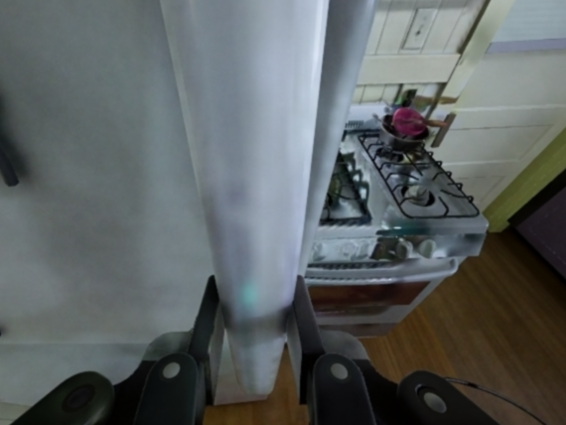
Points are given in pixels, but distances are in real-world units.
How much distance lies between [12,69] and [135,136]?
3.5 centimetres

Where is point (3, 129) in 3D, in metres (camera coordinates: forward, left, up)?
(0.072, 0.095, 0.028)

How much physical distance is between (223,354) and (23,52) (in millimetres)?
565

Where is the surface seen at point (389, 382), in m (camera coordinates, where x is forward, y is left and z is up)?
(0.070, -0.026, -0.042)

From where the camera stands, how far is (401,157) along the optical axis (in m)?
1.12

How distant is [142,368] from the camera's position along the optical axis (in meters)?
0.07

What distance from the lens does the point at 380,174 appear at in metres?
0.90

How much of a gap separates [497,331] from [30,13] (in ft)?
6.68

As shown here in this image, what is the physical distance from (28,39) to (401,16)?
1.07m

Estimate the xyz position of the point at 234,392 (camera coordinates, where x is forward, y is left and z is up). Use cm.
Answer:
(92.6, 18.1, -63.2)

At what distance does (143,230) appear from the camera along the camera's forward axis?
119mm

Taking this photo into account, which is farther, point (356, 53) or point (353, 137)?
point (353, 137)

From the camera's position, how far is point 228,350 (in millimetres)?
492

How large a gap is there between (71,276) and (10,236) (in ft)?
0.15

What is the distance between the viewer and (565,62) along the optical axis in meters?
1.18

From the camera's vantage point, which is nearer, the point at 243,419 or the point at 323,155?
the point at 323,155

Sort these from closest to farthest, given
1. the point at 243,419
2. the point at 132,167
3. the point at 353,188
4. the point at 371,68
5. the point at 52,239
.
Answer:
the point at 132,167 → the point at 52,239 → the point at 353,188 → the point at 371,68 → the point at 243,419

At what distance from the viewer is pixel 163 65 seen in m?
0.06

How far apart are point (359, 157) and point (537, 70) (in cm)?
97.3

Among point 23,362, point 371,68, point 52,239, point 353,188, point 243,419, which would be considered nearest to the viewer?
point 52,239

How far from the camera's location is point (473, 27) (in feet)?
2.88

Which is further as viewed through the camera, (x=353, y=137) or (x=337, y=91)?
(x=353, y=137)

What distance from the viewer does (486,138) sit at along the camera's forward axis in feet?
4.78
